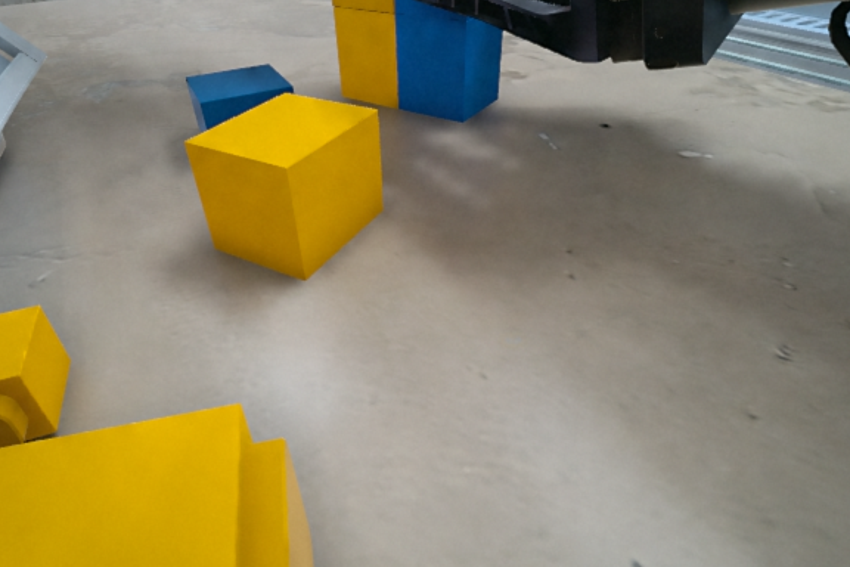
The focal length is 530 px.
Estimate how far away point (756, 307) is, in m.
0.12
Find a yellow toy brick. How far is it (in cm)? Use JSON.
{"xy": [295, 217], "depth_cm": 12.3}
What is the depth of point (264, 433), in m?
0.10
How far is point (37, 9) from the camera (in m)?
0.44
